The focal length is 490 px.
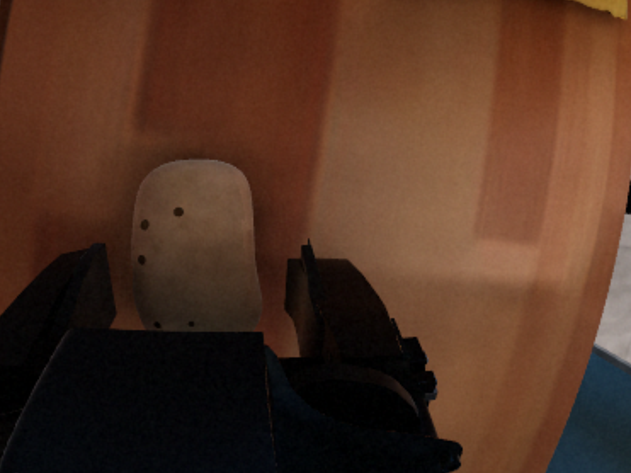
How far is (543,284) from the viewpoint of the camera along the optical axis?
0.182 metres

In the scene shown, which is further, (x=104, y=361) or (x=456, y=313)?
(x=456, y=313)

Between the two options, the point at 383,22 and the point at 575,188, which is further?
the point at 575,188

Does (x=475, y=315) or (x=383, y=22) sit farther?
(x=475, y=315)

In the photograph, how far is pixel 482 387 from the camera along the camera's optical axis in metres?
0.186

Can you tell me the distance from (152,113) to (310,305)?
84mm

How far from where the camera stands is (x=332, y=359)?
95 millimetres

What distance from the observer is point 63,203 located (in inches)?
5.78

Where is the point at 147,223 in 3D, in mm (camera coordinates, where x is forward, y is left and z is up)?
(123, 44, 3)

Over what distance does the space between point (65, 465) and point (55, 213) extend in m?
0.129

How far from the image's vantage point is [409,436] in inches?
3.10

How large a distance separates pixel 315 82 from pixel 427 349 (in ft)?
0.340

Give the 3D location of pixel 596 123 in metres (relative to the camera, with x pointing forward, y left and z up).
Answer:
(0.175, -0.116, 0.042)

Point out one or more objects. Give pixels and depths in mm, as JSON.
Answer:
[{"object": "beige potato", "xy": [182, 264], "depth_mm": 122}]

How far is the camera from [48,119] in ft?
0.462

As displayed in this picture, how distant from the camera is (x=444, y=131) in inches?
6.46

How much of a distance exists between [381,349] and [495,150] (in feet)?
0.352

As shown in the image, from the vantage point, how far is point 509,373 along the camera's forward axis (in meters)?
0.187
